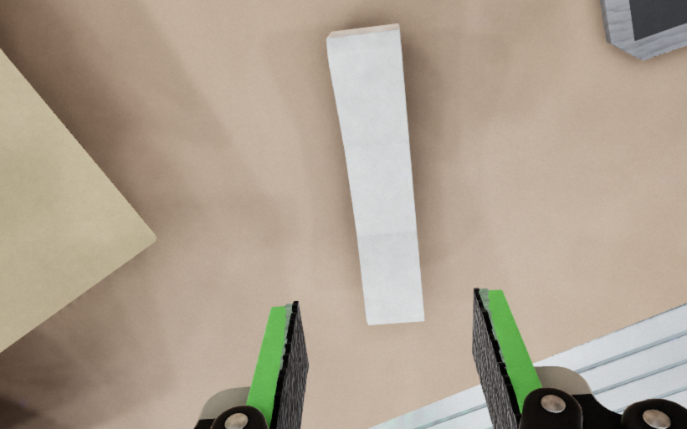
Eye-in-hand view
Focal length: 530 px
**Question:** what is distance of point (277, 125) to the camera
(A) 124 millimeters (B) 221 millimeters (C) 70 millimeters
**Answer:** (B) 221 millimeters

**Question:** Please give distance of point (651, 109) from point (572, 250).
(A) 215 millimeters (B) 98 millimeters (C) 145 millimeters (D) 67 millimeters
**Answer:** (D) 67 millimeters

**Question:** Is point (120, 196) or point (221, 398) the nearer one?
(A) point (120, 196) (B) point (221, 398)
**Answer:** (B) point (221, 398)

